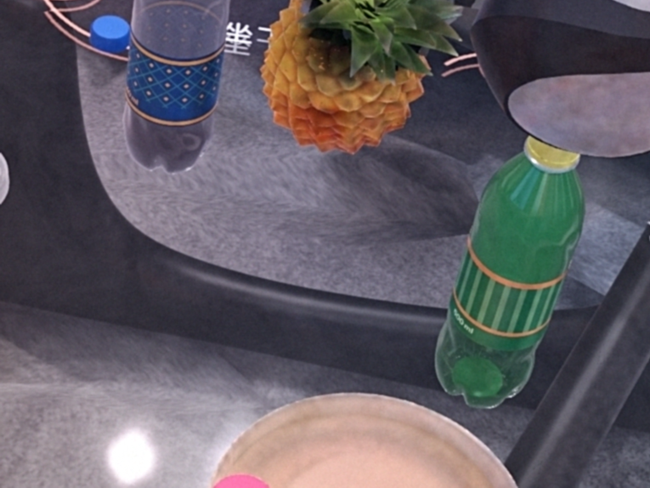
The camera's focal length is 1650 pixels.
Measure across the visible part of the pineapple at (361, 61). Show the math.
True span ≈ 9.3 cm
Edges: (289, 6), (412, 100)
Span in the image = √((412 - 289)² + (100 - 6)²) = 155 px
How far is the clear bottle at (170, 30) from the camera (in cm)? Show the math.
True span ≈ 6.3 cm
Edges: (131, 25), (225, 37)
Span in the image = √((225 - 131)² + (37 - 25)²) = 95 px
Depth = focal length × true span / span in the image = 1650 × 6.3 / 95 = 109.4 cm
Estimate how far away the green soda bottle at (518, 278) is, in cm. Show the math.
True span ≈ 6.3 cm
Edges: (461, 261), (560, 291)
Span in the image = √((560 - 461)² + (291 - 261)²) = 103 px
Depth = focal length × true span / span in the image = 1650 × 6.3 / 103 = 100.9 cm
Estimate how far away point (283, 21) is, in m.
0.975
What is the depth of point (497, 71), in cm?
64.0
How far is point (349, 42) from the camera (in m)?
0.931
